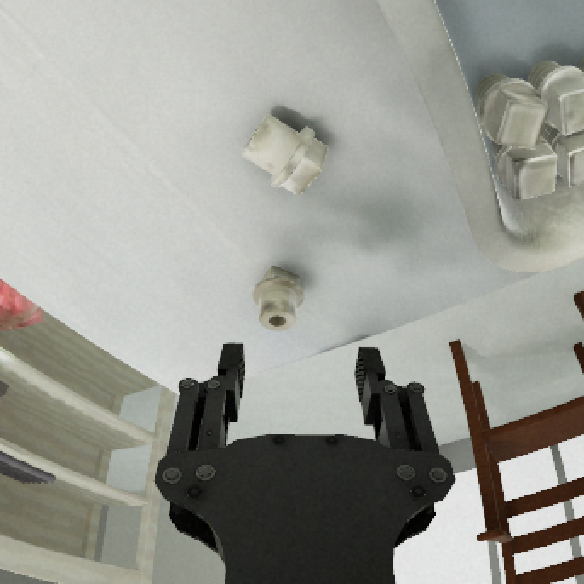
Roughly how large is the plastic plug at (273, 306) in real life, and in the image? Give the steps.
Physical size ≈ 3.2 cm
Opposite edges: (266, 328), (287, 270)
Size in the image = √((287 - 266)² + (328 - 270)²) = 62 px
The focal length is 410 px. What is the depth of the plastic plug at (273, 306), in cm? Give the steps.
Depth = focal length · physical size / size in the image = 410 · 3.2 / 62 = 21.2 cm
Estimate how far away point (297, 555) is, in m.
0.088
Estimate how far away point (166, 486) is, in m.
0.105
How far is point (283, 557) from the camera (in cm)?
8.8
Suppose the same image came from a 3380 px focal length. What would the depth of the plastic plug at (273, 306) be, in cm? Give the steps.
Depth = focal length · physical size / size in the image = 3380 · 3.2 / 62 = 174.5 cm
